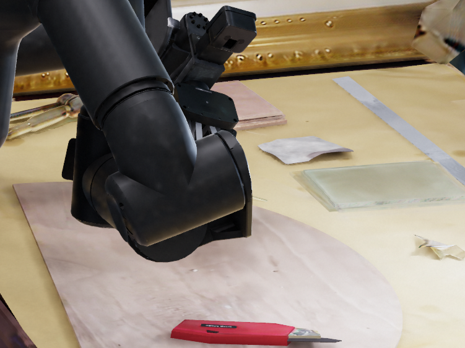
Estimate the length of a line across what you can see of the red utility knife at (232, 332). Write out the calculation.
True size ≈ 16.2 cm
Opposite edges: (172, 330), (320, 336)
Size in pixels = √((320 − 172)² + (336 − 330)²) = 148 px
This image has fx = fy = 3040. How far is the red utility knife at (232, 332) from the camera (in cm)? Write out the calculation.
Distance from the camera = focal length × true size / size in pixels = 3040 × 16.2 / 148 = 332.8 cm
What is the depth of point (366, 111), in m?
4.032
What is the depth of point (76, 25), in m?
2.887
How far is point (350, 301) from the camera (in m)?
3.432
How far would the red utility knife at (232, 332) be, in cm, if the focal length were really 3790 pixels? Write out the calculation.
Distance from the camera = focal length × true size / size in pixels = 3790 × 16.2 / 148 = 414.9 cm
